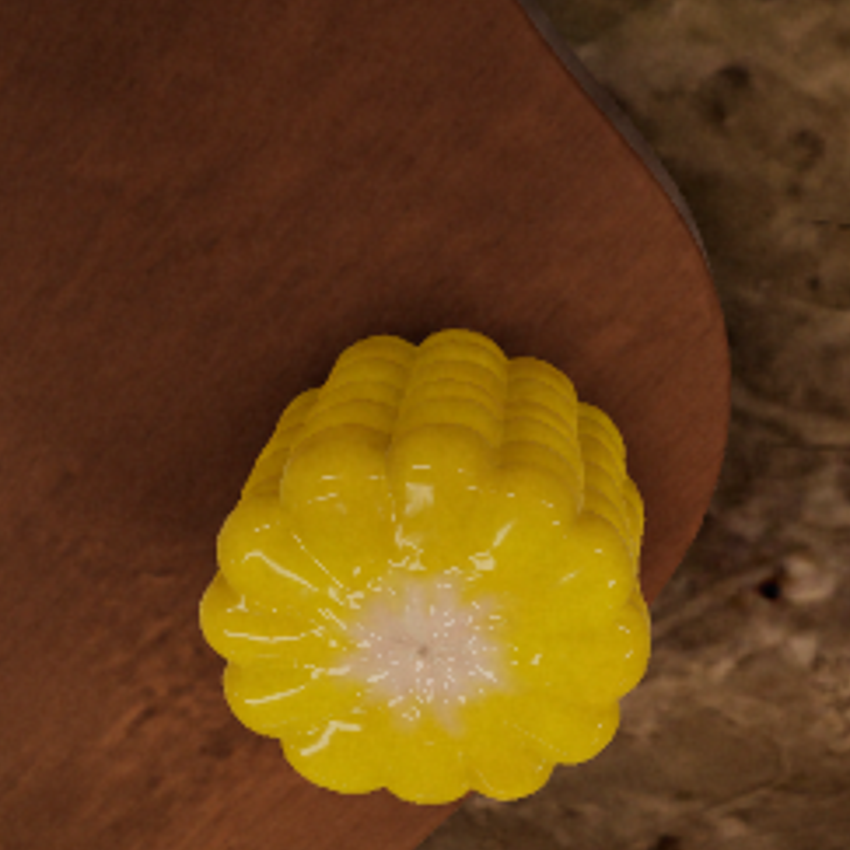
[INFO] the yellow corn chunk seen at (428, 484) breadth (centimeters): 4.2
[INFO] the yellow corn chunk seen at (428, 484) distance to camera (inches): 4.7
